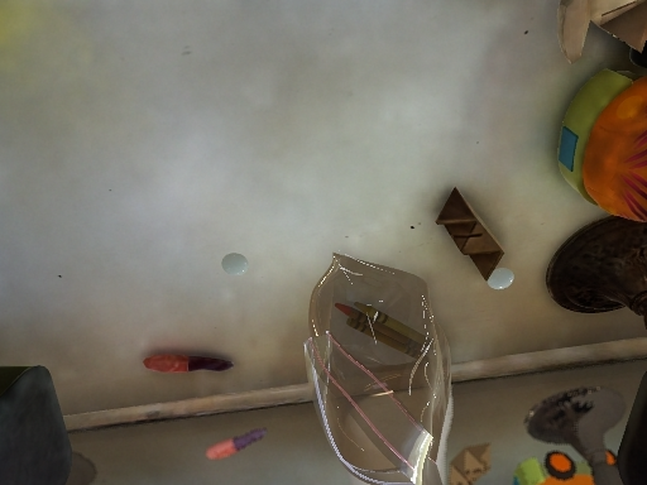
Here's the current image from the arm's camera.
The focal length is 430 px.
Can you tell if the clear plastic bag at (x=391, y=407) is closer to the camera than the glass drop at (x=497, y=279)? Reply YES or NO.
YES
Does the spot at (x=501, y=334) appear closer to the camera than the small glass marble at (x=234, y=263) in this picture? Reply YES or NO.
NO
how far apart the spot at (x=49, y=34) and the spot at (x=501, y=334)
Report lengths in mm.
~367 millimetres
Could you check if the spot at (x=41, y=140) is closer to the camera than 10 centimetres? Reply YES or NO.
NO
